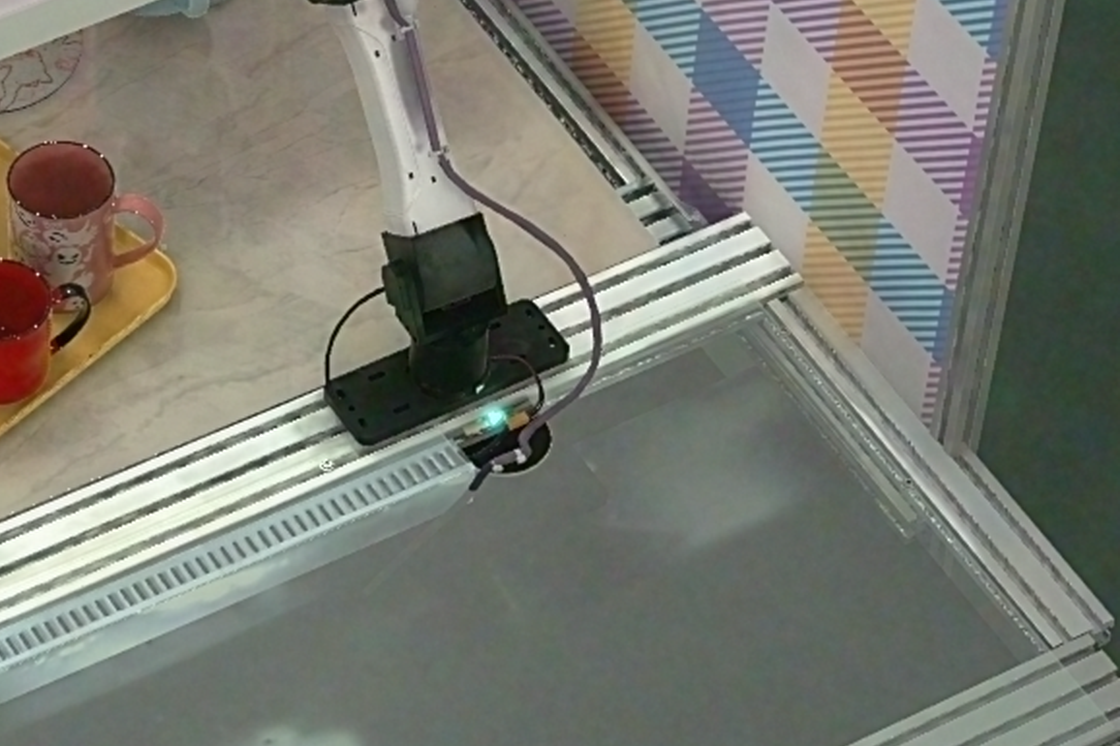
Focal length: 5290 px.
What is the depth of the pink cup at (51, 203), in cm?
448.4
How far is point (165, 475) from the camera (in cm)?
423.8
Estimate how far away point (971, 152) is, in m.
4.078
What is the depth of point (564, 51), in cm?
465.9
